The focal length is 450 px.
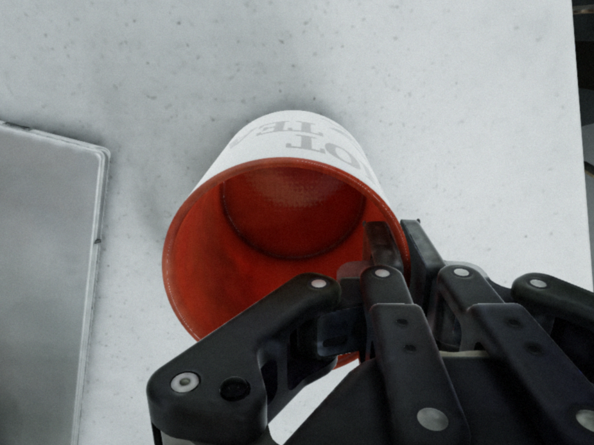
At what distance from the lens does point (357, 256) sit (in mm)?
212

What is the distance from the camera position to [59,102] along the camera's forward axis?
23.4 cm

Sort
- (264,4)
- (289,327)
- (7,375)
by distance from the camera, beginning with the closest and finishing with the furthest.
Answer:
(289,327), (264,4), (7,375)

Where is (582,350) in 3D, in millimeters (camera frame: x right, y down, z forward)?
(74, 33, 120)

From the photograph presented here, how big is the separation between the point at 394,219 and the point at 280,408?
65 millimetres

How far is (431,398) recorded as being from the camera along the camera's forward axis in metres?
0.08

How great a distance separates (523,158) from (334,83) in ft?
0.36

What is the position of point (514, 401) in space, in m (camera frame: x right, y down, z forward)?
(0.041, 0.034, 0.086)

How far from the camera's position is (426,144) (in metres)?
0.24

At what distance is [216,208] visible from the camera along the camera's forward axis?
21.9cm

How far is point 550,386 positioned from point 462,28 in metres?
0.19

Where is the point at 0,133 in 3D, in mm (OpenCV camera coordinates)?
(-145, -44, 219)

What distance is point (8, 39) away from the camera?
8.77 inches

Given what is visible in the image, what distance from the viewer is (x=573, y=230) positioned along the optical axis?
0.26 m

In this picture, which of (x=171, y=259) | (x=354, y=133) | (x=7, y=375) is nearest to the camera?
(x=171, y=259)

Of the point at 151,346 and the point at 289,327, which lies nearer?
the point at 289,327

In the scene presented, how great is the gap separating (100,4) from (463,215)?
218mm

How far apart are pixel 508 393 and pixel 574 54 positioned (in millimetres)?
204

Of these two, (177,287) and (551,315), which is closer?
(551,315)

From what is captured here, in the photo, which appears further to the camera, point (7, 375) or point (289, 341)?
point (7, 375)

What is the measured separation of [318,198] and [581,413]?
0.543 ft

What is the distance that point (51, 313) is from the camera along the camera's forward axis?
0.26m

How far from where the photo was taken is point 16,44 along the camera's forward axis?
224 mm
